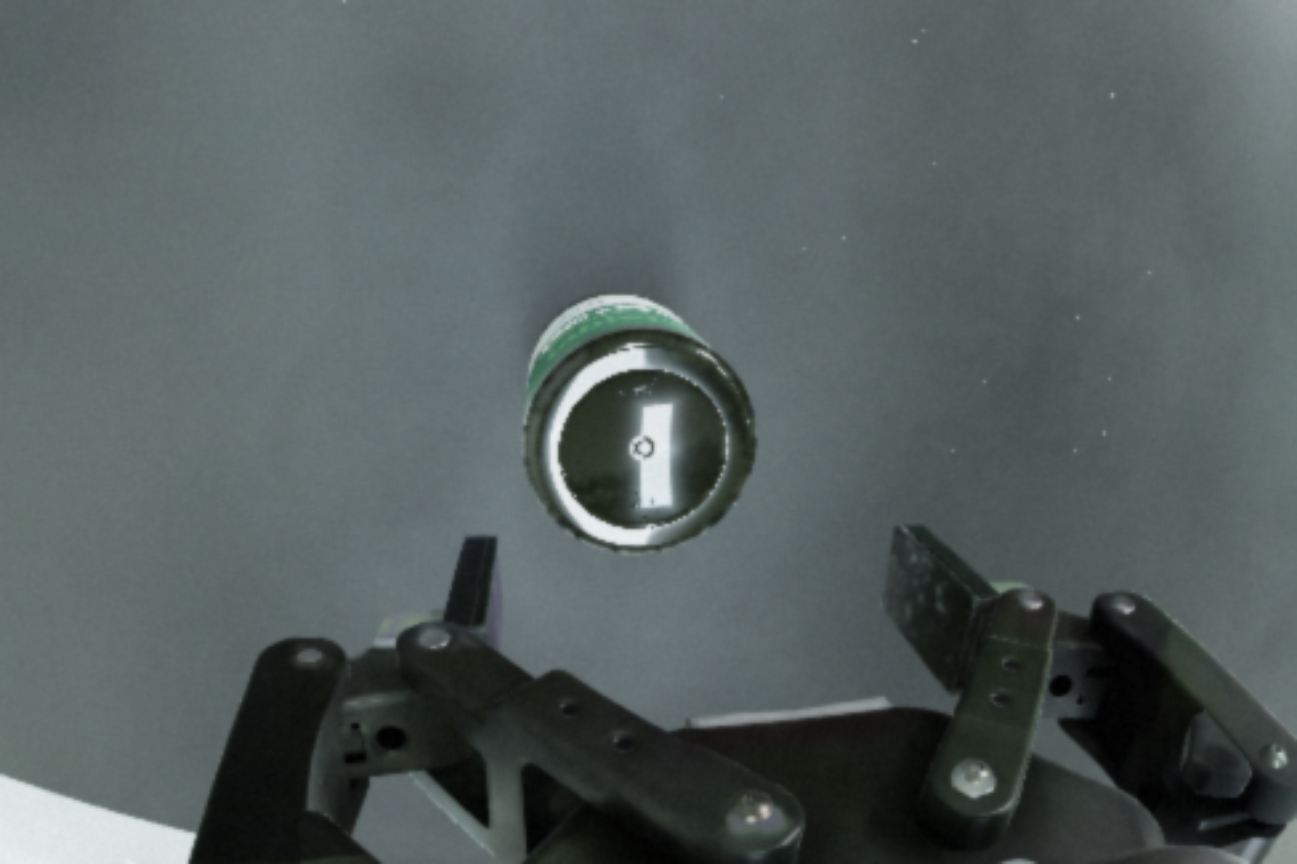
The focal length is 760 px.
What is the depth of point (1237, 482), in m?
0.34
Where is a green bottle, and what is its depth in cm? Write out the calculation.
Pixel: (628, 447)
Endpoints: (524, 422), (754, 422)
Size in the image = 754 - 524 = 230 px
Physical size: about 6.1 cm
Depth = focal length * physical size / size in the image = 760 * 6.1 / 230 = 20.2 cm
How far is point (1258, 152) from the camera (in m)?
0.29
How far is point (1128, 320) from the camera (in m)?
0.31
